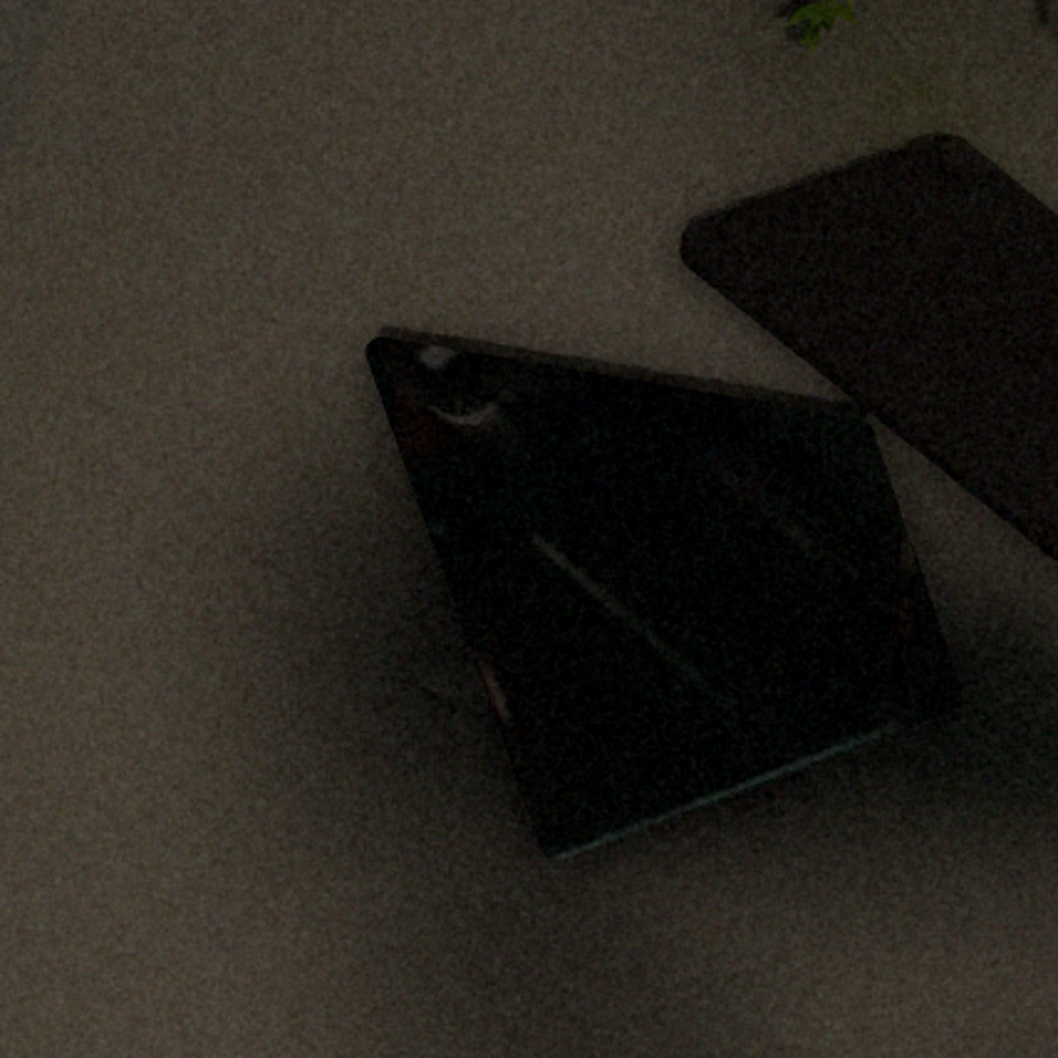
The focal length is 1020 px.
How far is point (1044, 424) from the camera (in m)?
0.291
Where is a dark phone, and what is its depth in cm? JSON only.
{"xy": [779, 548], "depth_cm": 29.1}
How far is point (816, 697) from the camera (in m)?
0.276
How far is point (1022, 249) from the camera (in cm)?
31.0
